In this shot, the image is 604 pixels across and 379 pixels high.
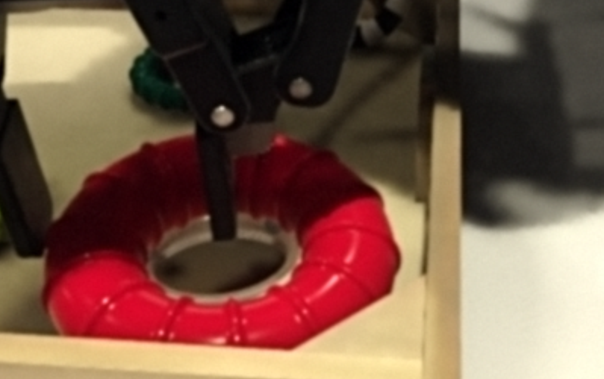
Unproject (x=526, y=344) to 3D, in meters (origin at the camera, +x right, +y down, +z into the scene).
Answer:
(0.067, 0.047, 0.257)

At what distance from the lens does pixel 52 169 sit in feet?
1.116

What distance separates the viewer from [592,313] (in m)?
0.267

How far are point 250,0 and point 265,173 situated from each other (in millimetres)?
217

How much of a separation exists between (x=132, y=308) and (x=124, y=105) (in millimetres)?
187

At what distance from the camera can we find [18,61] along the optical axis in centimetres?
41.6

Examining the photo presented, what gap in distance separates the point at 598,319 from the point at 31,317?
0.175 metres

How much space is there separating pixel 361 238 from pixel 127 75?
0.211 m

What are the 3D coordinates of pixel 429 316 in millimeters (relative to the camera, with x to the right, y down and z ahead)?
(29, 29, 194)

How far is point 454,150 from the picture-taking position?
250 millimetres

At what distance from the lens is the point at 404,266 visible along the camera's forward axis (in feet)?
0.931

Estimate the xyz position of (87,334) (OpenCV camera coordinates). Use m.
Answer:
(-0.050, 0.034, 0.206)

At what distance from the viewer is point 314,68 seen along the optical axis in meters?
0.195

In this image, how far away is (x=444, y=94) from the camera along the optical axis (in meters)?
0.278

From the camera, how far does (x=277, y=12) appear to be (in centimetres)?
21.2

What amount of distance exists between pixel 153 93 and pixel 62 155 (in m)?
0.046

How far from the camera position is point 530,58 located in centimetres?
41.1
